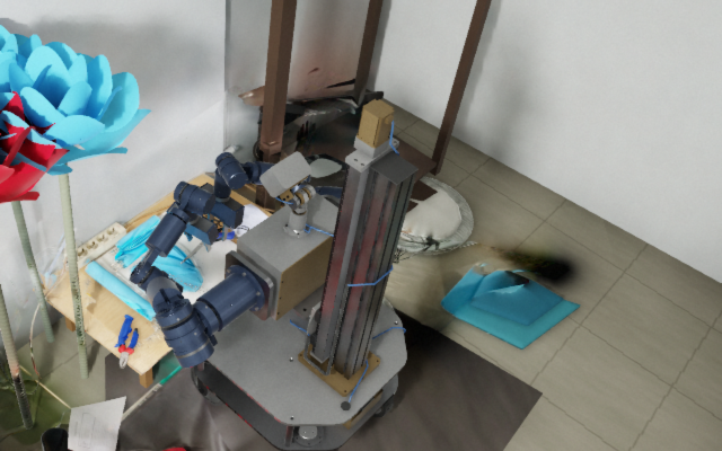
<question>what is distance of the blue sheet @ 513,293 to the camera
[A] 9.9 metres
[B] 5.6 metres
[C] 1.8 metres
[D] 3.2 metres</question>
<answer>D</answer>
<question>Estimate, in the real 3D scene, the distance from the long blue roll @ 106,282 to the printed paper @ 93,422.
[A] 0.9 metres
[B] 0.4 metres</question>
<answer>B</answer>
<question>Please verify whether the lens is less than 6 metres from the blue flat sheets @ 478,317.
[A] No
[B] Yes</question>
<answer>B</answer>
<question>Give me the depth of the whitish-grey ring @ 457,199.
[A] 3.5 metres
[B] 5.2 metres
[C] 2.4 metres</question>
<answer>A</answer>
